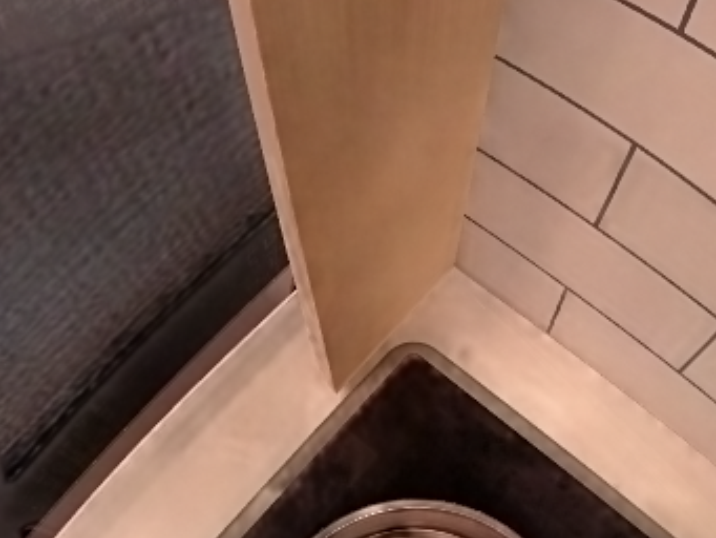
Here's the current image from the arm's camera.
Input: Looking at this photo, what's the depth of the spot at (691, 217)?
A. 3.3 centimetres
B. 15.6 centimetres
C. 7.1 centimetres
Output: B. 15.6 centimetres
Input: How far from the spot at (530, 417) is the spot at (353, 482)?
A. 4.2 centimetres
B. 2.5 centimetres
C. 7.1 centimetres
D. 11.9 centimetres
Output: C. 7.1 centimetres
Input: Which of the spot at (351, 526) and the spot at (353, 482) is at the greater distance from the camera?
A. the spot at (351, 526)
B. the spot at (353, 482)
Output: B. the spot at (353, 482)
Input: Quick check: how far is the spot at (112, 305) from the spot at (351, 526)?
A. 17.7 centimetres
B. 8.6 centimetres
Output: A. 17.7 centimetres
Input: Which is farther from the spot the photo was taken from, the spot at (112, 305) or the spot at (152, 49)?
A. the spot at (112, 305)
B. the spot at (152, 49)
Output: A. the spot at (112, 305)
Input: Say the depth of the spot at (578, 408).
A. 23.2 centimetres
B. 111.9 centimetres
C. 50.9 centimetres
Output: A. 23.2 centimetres
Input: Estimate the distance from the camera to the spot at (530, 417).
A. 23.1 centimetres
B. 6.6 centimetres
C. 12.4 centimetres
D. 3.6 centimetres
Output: A. 23.1 centimetres
